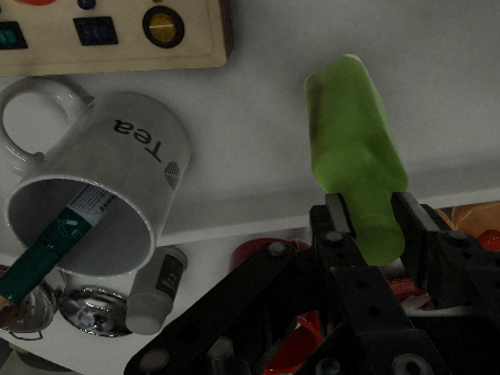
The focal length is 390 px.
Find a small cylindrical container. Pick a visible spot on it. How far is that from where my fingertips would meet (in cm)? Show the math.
Where the fingertips would meet: at (364, 214), depth ≈ 16.5 cm
Small cylindrical container: at (169, 260), depth ≈ 35.4 cm
Ahead = object depth - fingertip depth = 35.4 - 16.5 = 18.9 cm
Right of the fingertips ≈ -13.1 cm
Down from the fingertips ≈ 7.0 cm
Total distance = √(ahead² + right² + down²) = √(18.9² + (-13.1)² + 7.0²) = 24.0 cm
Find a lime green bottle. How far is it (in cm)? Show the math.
Pixel: (358, 109)
Edges: (314, 177), (397, 148)
Size in the image = √((397 - 314)² + (177 - 148)²) = 88 px
Physical size ≈ 3.8 cm
Distance = focal length × physical size / size in the image = 390 × 3.8 / 88 = 16.8 cm
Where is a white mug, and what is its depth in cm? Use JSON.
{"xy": [148, 147], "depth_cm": 23.6}
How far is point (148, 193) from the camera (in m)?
0.216
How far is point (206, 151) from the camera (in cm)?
29.8
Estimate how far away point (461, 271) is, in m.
0.095
